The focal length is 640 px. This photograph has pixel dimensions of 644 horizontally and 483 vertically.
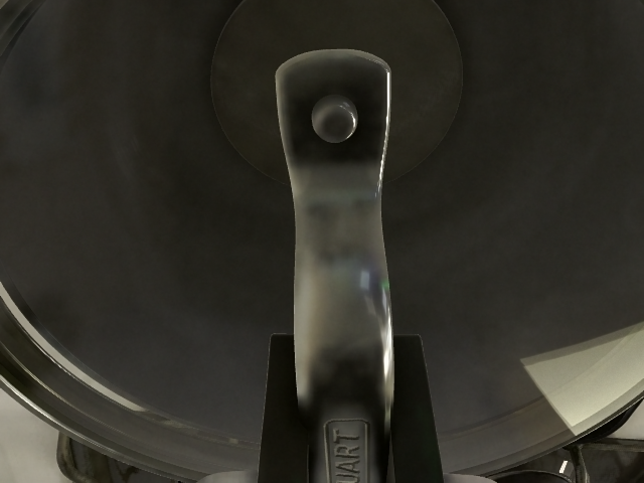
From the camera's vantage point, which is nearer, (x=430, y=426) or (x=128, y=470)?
(x=430, y=426)

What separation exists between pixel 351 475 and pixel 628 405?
9.2 cm

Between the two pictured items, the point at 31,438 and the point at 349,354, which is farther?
the point at 31,438

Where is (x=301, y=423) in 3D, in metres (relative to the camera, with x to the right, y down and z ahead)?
(-0.003, 0.028, 0.100)

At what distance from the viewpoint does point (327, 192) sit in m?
0.102

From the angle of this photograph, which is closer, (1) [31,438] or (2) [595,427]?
(2) [595,427]

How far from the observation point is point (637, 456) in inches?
18.81

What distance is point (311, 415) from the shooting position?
0.319 feet

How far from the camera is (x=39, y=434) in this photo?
41.2 centimetres

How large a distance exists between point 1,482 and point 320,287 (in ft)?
1.469

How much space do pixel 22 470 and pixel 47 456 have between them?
2.8 cm

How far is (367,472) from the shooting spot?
106 millimetres

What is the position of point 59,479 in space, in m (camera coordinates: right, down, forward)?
(-0.185, 0.168, 0.450)

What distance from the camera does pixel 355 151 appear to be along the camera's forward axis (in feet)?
0.330

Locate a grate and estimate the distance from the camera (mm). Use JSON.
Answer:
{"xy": [577, 463], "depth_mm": 411}

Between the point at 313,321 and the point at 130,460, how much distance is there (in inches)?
4.27

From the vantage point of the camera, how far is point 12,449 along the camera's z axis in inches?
16.65

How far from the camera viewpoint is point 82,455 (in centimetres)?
42.5
